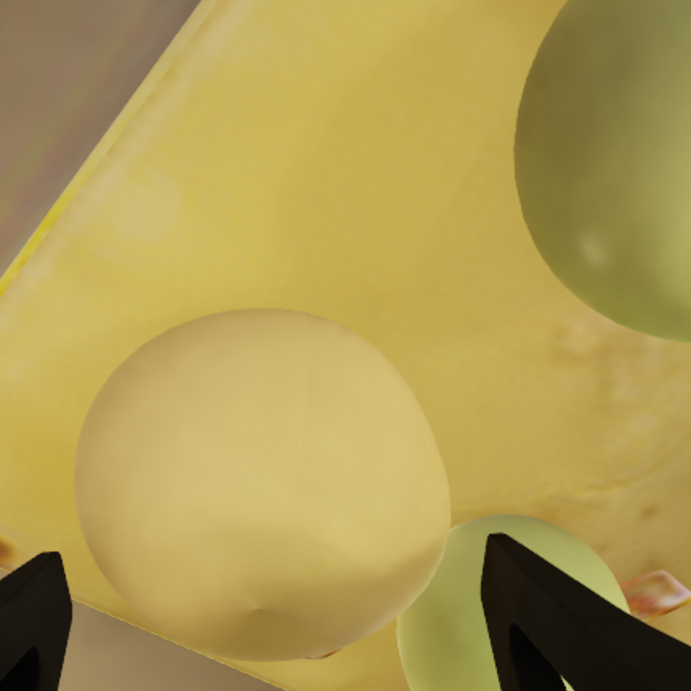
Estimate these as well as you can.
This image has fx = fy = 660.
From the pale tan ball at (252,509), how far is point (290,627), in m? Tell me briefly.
About 0.027m, straight-line.
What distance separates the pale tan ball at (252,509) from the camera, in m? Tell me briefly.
Estimated at 0.089m.
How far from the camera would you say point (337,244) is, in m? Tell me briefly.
0.125m, roughly.
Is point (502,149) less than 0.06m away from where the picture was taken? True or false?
false
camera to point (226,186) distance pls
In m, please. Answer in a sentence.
The camera is 0.118m from point (226,186).
